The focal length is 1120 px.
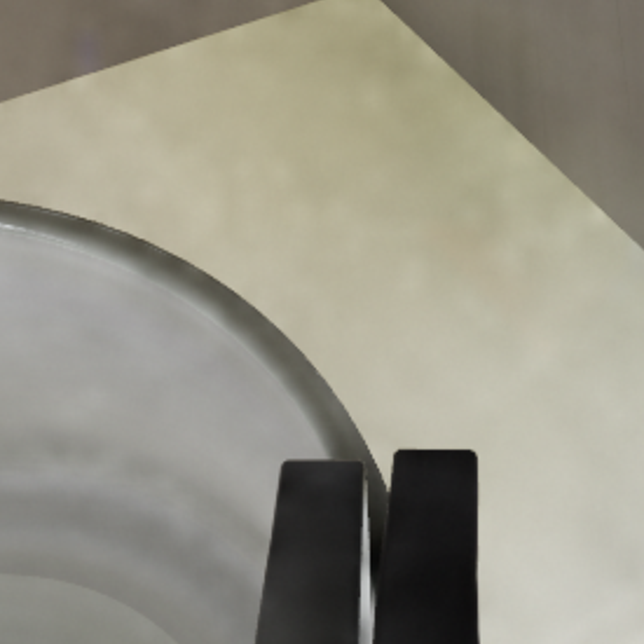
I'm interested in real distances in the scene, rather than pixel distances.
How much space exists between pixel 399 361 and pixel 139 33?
11.5 centimetres

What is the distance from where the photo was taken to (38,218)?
0.130 meters

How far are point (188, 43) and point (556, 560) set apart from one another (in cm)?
15.7

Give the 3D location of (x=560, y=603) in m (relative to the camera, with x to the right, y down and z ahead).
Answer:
(0.037, 0.043, 0.167)

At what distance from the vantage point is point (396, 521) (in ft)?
0.279

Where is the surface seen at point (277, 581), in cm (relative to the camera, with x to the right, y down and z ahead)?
(-0.3, 1.9, 8.1)

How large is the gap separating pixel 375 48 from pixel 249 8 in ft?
0.114

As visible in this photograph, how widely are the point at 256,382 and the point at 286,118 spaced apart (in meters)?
0.139

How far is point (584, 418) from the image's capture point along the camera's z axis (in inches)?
7.51

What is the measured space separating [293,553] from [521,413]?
0.115 m

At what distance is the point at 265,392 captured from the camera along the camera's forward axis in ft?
0.393

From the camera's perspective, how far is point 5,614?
6.23 inches

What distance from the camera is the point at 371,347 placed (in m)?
0.204

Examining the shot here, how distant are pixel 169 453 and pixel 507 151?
0.117 meters

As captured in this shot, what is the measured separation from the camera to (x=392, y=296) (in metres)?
0.212

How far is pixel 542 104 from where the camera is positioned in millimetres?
231

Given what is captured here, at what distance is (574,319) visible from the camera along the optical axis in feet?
0.676

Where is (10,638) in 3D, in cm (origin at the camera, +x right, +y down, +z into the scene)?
(-4.3, 4.4, 15.5)
